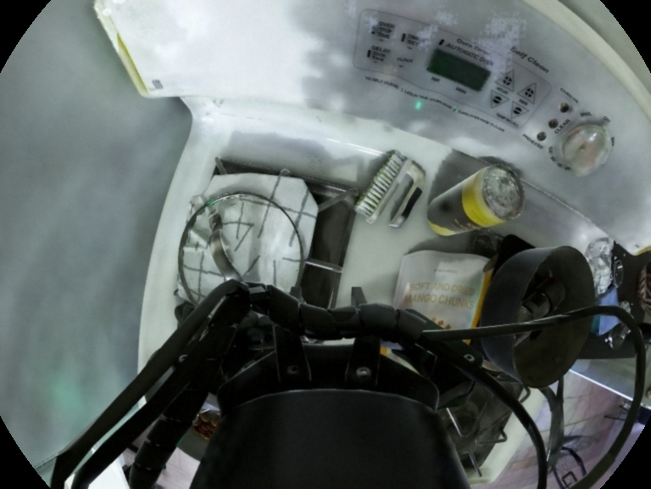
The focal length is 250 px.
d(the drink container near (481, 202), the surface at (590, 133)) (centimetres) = 12.1
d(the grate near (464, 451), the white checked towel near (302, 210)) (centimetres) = 45.7
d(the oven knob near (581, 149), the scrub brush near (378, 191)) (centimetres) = 23.5
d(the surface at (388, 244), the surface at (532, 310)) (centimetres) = 21.5
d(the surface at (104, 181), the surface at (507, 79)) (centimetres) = 43.9
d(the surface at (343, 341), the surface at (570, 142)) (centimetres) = 34.4
